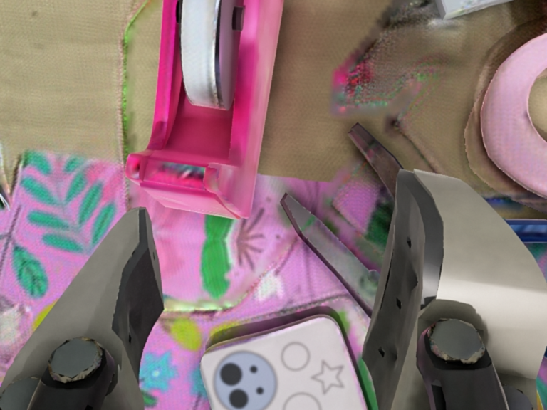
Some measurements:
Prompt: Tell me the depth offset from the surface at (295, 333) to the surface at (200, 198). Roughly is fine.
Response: -5 cm.

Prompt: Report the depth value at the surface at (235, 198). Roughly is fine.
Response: 25 cm.

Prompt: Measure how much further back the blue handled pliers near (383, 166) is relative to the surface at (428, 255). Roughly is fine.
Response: 21 cm.

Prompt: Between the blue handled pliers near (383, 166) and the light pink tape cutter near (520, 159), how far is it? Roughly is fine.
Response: 7 cm.

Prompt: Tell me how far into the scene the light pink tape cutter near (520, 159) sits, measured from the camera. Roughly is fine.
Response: 27 cm.

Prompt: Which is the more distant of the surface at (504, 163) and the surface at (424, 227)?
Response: The surface at (504, 163).

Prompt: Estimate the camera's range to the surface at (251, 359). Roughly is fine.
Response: 29 cm.

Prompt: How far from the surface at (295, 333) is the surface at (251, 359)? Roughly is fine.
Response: 3 cm.

